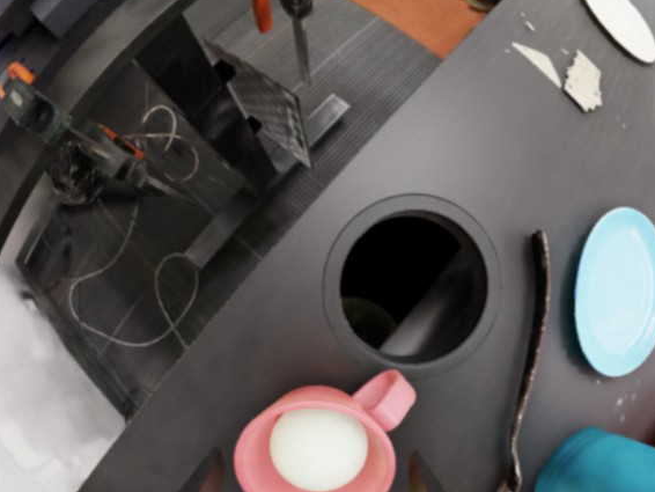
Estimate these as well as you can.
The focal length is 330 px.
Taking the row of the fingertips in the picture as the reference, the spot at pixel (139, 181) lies above it.
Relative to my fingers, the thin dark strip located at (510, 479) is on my right.
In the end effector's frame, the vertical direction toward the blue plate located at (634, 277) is up.
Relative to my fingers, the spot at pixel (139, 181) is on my left.
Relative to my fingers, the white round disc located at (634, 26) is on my right.
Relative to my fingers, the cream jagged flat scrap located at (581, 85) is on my right.
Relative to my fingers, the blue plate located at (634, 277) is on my right.
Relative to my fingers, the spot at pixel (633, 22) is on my right.
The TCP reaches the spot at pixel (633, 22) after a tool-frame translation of 28.9 cm right, 28.0 cm up and 8.3 cm forward.
